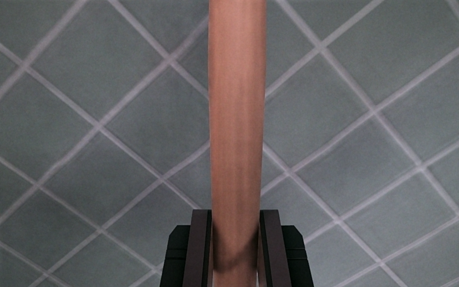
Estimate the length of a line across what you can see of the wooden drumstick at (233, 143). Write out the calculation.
True size: about 1.5 cm
Edge pixels: (209, 143), (262, 143)
Size in the image = 262 - 209 = 53 px
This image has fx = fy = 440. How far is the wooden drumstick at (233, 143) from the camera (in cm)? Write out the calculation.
Depth = focal length * true size / size in the image = 440 * 1.5 / 53 = 12.5 cm
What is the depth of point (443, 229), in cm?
22.6
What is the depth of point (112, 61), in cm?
18.3
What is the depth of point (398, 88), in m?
0.19
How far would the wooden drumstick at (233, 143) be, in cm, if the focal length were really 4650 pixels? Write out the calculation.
Depth = focal length * true size / size in the image = 4650 * 1.5 / 53 = 131.6 cm
